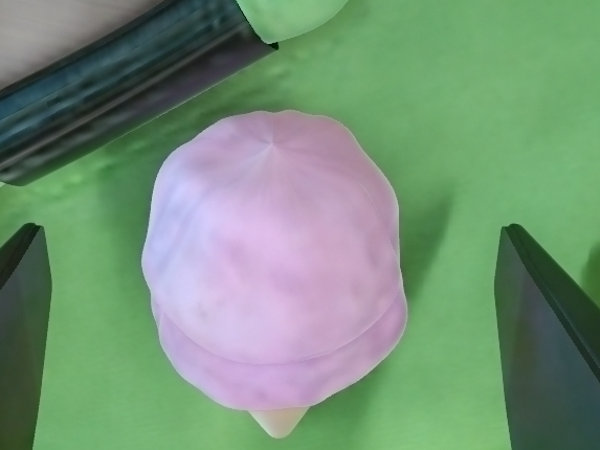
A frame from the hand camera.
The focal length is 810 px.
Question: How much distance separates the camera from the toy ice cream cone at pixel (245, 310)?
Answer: About 10.1 cm from the camera.

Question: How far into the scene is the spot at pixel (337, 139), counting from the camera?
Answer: Estimated at 10.5 cm.

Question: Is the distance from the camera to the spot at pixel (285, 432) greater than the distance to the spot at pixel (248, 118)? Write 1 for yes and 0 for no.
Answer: 1

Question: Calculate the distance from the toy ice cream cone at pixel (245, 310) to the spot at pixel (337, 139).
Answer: I get 2.5 cm.

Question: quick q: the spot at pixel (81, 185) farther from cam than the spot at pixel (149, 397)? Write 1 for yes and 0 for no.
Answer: 0

